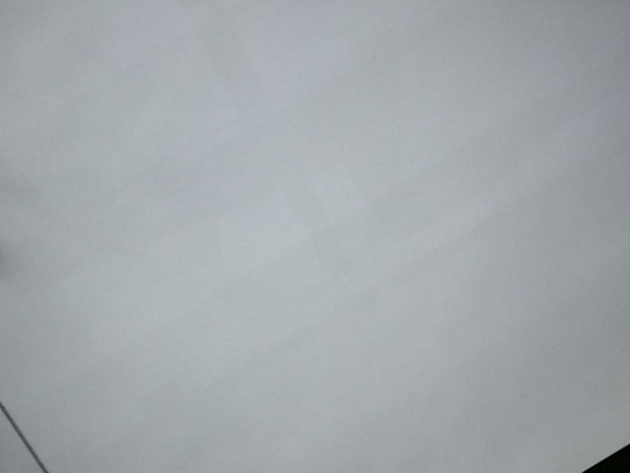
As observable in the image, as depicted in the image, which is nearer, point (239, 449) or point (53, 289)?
point (53, 289)

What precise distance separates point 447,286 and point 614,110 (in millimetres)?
127

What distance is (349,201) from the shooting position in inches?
57.58

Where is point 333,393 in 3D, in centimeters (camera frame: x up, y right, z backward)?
(-8.3, 1.0, -152.8)

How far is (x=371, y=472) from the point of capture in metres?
1.57

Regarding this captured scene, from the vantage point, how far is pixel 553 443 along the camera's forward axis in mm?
1609

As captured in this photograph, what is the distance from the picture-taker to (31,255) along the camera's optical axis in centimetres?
140.8

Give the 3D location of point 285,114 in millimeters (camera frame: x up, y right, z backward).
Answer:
(60, -14, -1419)

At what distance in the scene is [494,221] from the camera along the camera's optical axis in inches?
59.26

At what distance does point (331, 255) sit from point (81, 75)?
186 millimetres

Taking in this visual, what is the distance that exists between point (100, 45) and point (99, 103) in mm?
32

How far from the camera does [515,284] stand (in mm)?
1534

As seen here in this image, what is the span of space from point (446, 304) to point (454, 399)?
6.5cm

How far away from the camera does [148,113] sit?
1.39 meters

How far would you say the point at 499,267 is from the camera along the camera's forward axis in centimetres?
152.4

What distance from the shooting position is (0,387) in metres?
1.45

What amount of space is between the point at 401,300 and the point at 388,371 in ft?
0.15

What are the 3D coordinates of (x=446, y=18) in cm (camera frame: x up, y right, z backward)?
(10.7, 6.5, -142.3)

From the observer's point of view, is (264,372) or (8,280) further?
(264,372)

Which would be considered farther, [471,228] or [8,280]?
[471,228]

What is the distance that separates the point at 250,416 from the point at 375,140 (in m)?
0.17
